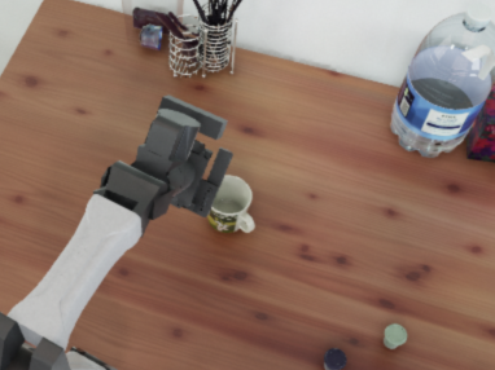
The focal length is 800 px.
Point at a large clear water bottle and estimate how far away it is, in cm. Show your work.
Location: (424, 117)
Edge pixels: (409, 65), (484, 103)
Apparent size = sqrt((484 - 409)**2 + (103 - 65)**2) = 84 px
Physical size ~ 14.3 cm
Depth = focal length * physical size / apparent size = 800 * 14.3 / 84 = 136.2 cm
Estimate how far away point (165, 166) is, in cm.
98.8
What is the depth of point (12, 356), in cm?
89.1
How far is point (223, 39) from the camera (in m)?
1.543
